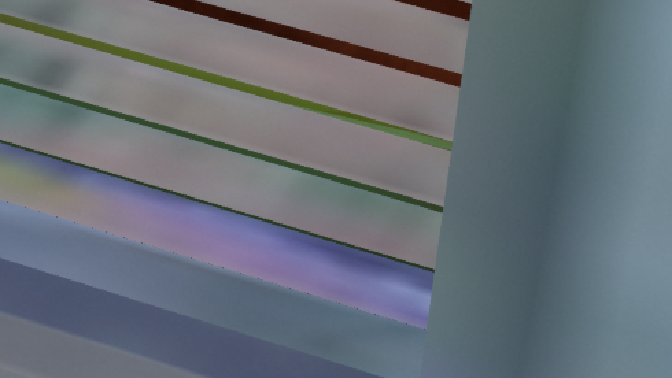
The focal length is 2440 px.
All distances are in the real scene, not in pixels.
distance from the point at 185,0 to the point at 421,2?
Answer: Roughly 7.3 cm in a straight line.
distance from the point at 414,67 to the point at 421,69?
Answer: Roughly 0.2 cm in a straight line.
How much distance separates the camera from the point at 421,69?
Answer: It's about 73.2 cm away.
does the point at 414,67 sit further than 100 cm away from the lens
Answer: No.
